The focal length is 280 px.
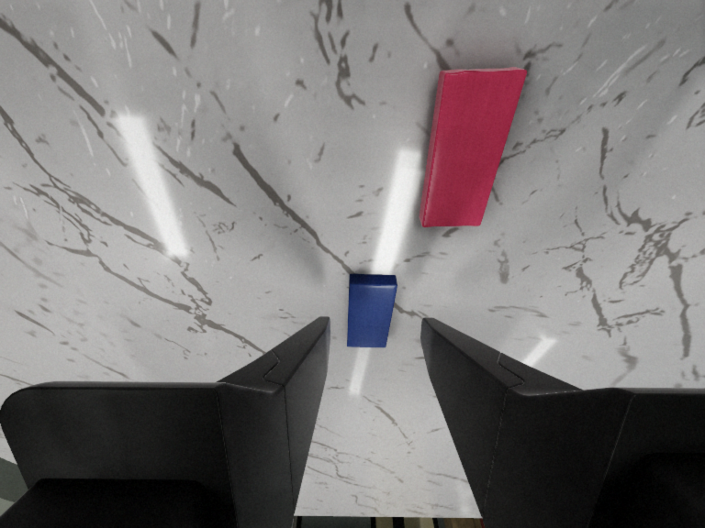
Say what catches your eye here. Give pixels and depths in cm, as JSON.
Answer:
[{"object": "blue domino", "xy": [375, 291], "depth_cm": 11.3}, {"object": "crimson domino", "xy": [486, 101], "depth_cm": 7.0}]

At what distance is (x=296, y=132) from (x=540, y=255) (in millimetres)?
101

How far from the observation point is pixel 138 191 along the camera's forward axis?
0.305ft

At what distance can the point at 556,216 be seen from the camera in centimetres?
9.8

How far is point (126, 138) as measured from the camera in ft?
0.271

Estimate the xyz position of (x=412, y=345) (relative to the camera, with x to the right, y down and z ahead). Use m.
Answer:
(0.032, 0.043, 0.147)

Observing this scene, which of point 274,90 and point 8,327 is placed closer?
point 274,90

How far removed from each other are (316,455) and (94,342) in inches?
7.98

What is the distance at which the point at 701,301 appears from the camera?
0.124 m

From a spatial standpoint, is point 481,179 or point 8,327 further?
point 8,327

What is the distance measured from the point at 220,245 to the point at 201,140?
0.127ft

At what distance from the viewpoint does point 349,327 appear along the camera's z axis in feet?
0.421

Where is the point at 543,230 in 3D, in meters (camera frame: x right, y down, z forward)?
(0.070, -0.012, 0.102)

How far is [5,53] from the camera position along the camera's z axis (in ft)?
0.229

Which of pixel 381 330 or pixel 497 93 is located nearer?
pixel 497 93

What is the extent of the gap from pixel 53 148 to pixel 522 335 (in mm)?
200

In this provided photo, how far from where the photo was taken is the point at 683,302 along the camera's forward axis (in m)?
0.125

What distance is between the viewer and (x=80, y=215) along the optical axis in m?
0.099
